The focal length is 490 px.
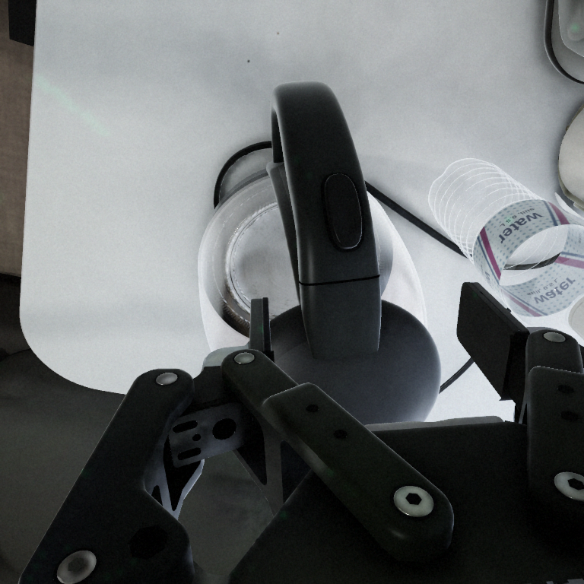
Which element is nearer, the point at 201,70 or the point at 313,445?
the point at 313,445

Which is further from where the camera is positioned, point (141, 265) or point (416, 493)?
point (141, 265)

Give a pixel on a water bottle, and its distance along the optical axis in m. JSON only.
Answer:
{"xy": [547, 265], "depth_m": 0.259}

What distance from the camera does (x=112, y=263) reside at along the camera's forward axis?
0.408m

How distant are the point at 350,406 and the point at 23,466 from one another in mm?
971

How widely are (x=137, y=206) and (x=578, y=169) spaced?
340 mm

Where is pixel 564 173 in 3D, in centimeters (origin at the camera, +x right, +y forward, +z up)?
(21.8, 38.9, 9.5)

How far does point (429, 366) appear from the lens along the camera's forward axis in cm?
24.7

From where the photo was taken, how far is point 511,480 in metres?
0.085

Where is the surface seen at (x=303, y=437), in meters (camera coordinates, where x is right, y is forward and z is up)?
(0.002, 0.088, -0.026)

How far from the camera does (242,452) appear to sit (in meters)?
0.122

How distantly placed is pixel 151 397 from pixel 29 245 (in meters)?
0.344

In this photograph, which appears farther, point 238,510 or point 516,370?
point 238,510

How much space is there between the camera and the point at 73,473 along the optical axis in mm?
997

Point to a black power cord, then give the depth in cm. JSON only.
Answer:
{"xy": [372, 190], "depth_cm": 38.9}

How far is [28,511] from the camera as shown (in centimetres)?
105.3

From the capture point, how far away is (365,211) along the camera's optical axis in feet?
0.705

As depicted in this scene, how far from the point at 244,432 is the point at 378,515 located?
5.4 centimetres

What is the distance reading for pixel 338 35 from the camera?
0.334 m
